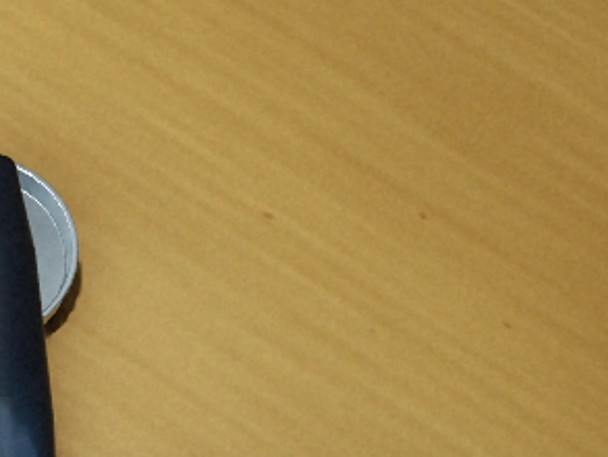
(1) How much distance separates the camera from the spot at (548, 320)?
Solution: As far as I can tell, the spot at (548, 320) is 0.731 m from the camera.
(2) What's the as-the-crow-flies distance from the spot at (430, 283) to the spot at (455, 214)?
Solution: The distance of the spot at (430, 283) from the spot at (455, 214) is about 0.017 m.
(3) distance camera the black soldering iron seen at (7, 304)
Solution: The black soldering iron seen at (7, 304) lies at roughly 0.693 m from the camera.
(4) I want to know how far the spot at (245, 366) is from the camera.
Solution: The range from the camera to the spot at (245, 366) is 0.718 m.
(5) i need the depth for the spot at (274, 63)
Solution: From the lens, the spot at (274, 63) is about 0.758 m away.
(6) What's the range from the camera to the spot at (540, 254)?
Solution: The distance from the camera to the spot at (540, 254) is 0.739 m.
